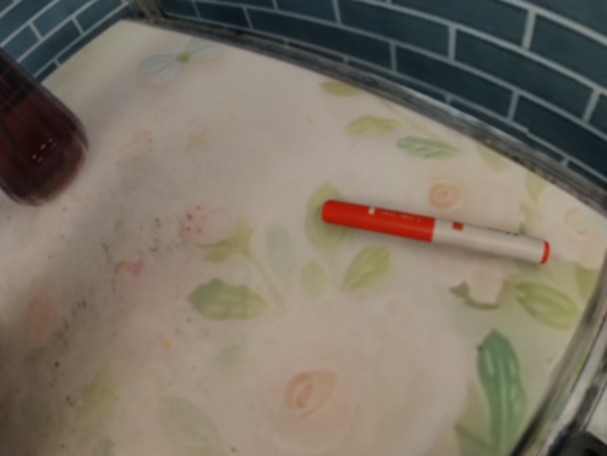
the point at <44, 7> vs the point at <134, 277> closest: point at <134, 277>
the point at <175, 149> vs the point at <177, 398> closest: point at <177, 398>
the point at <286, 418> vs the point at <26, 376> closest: point at <286, 418>
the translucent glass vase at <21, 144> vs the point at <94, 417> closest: point at <94, 417>
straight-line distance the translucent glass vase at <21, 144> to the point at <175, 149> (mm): 137
